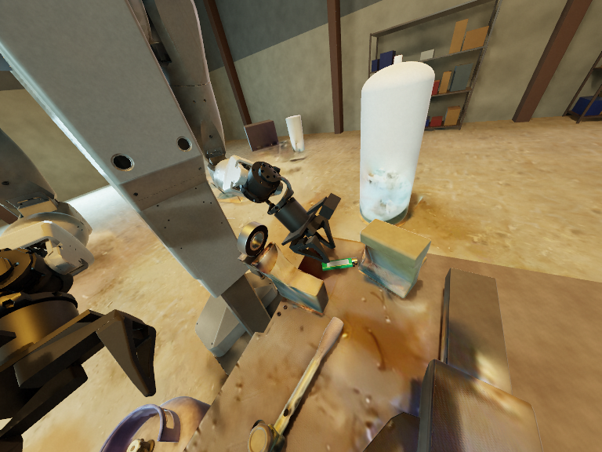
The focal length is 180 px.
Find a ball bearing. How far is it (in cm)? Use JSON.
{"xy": [250, 247], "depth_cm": 32.3}
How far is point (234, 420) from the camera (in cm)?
26.3
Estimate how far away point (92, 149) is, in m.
0.310
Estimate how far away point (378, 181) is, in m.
1.577
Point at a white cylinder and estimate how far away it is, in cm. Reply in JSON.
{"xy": [393, 126], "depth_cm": 129.5}
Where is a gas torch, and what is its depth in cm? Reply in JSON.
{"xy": [260, 434], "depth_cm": 20.2}
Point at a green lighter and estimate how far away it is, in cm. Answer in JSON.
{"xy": [346, 264], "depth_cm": 40.5}
